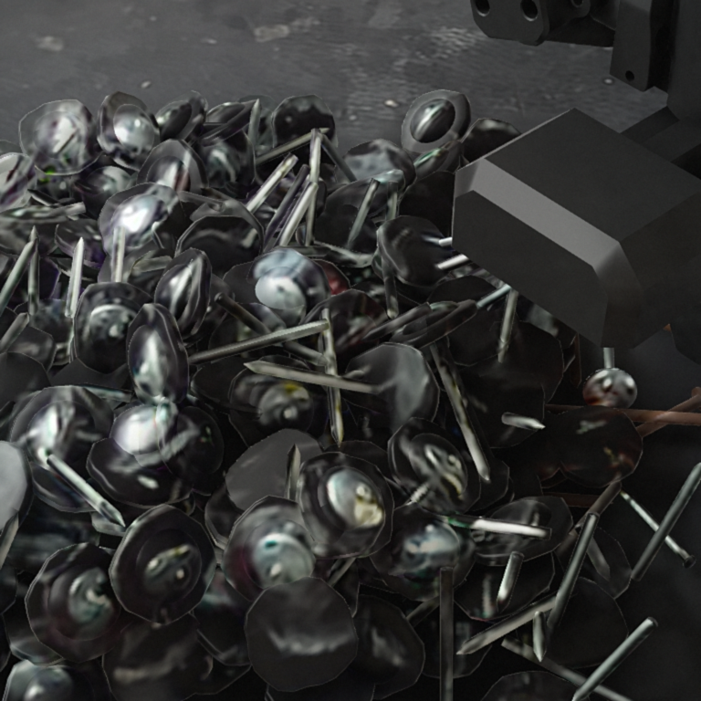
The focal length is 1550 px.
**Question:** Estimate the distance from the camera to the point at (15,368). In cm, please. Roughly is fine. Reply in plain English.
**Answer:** The depth is 43 cm.

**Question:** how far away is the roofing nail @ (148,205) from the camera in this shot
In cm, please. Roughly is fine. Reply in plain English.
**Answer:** I'd say 46 cm.

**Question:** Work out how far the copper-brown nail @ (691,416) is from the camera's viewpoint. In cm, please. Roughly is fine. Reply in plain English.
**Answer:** It's roughly 46 cm from the lens.

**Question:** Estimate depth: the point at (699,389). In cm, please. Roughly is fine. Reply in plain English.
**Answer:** That's 47 cm.

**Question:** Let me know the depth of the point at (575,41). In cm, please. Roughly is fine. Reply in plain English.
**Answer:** 43 cm or so.

